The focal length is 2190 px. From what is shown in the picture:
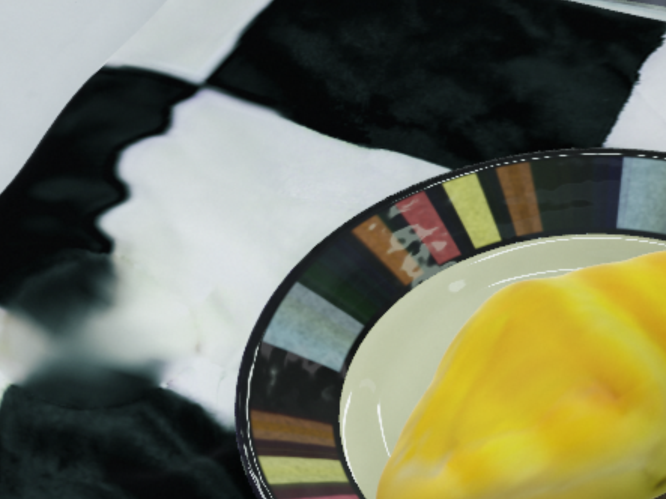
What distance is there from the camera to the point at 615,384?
0.65 m

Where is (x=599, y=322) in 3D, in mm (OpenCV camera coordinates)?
(80, 22, 661)

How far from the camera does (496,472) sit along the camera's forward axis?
2.130 feet

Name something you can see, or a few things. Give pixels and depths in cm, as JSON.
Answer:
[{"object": "yellow croissant", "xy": [517, 381], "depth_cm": 65.5}]

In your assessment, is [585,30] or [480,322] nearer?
[480,322]

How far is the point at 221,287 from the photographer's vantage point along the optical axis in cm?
77.1

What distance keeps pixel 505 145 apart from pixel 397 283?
89mm

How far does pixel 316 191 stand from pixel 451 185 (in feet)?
0.18

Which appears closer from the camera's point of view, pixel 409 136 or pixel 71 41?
pixel 409 136

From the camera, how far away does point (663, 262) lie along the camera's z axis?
2.287 feet

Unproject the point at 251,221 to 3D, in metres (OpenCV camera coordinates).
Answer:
(-0.029, -0.010, 0.787)

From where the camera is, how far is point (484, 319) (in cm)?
67.8

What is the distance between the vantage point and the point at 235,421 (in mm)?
695

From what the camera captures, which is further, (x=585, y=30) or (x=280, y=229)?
(x=585, y=30)

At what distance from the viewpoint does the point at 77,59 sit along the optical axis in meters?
0.90

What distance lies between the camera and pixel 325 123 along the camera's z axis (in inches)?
32.63

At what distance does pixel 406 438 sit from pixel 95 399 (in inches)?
4.98

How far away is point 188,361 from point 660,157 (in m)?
0.18
